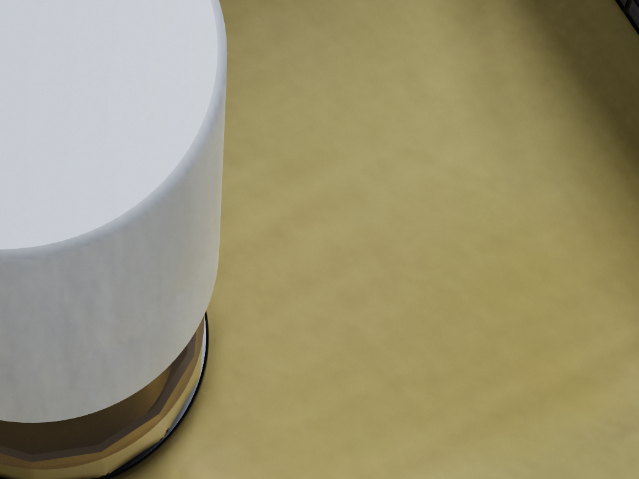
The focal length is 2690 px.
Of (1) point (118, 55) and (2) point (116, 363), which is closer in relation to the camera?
(1) point (118, 55)

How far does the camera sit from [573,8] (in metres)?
0.579

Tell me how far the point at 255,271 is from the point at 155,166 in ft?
0.514

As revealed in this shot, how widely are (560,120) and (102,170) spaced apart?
0.190 m

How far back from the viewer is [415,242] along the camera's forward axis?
1.835 feet

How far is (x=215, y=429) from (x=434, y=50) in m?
0.096

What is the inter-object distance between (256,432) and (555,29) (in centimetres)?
11.0

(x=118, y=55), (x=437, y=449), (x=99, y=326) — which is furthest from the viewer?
(x=437, y=449)

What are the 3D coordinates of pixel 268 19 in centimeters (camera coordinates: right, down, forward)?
(-1.1, -4.7, 57.4)

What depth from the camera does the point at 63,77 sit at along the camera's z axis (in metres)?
0.404

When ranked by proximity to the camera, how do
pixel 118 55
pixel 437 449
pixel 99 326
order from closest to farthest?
pixel 118 55 → pixel 99 326 → pixel 437 449

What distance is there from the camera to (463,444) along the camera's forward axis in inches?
21.48

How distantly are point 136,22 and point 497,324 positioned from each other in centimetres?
16.8

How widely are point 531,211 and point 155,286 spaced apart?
5.79 inches

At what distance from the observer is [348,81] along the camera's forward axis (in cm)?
57.1

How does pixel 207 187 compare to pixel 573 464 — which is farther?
pixel 573 464

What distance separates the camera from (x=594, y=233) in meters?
0.562

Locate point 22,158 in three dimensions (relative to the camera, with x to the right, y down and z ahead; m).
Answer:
(-0.044, -0.012, 0.399)

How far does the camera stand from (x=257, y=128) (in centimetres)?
56.6

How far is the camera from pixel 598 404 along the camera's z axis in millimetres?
550

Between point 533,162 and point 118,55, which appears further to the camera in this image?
point 533,162

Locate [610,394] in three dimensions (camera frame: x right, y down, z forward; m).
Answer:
(0.060, 0.032, 0.551)

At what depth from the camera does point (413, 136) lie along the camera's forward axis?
56.7cm
